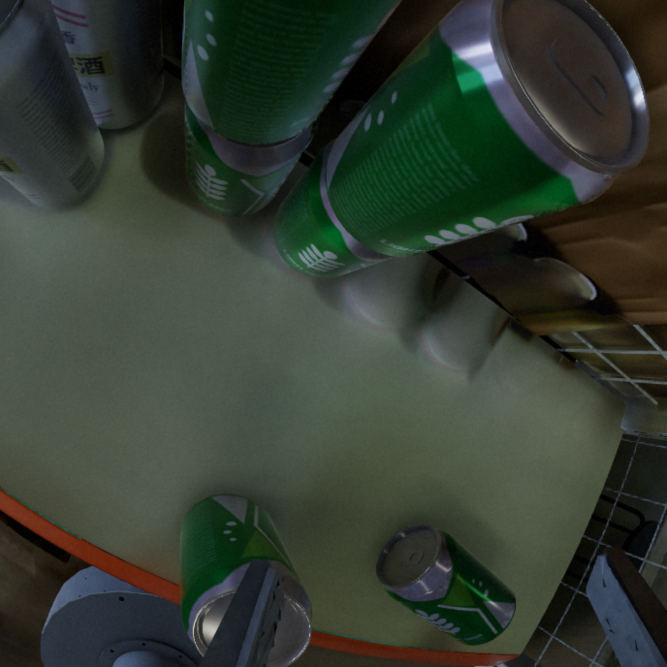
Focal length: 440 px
What lateral and vertical jog brings the TCP onto the line toward the green can @ 443,598?
2.0 centimeters right, 15.6 centimeters down
Which of point 277,61 and point 653,540 is closer to the fingertips?
Point 277,61
side-to-side offset of point 381,558 from fingertips
2.2 centimeters left
How far is it, along the gripper's heading, from the fingertips to the green can @ 443,598?
Around 12.5 centimeters
